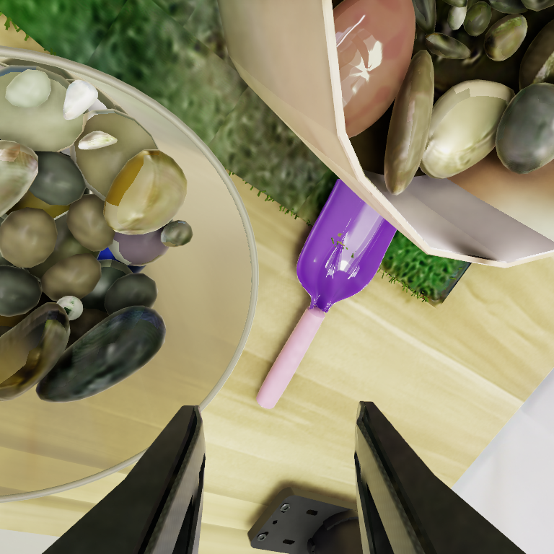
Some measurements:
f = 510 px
Is the black pebble located at (102, 350) in front of the purple shovel located at (320, 257), as seen from the camera? Write 1 for yes and 0 for no.
=> 1
Depth reading at the green pebble located at (171, 233)? Reply in plain English.
=> Around 9.9 inches.
Estimate the camera's range to the spot at pixel (86, 277). Reply in plain English.
=> Looks like 10.1 inches.
Of the spot at pixel (547, 190) and the olive brown pebble located at (407, 129), which sits deeper in the scene? Reply in plain English.
=> The spot at pixel (547, 190), I'd say.
Give the depth of the tan pebble located at (137, 208) relative to the camera. Reply in plain English.
=> It's 9.1 inches away.
How far is the spot at pixel (203, 5) from where the picture was taken? Reply in plain English.
=> Approximately 11.4 inches.
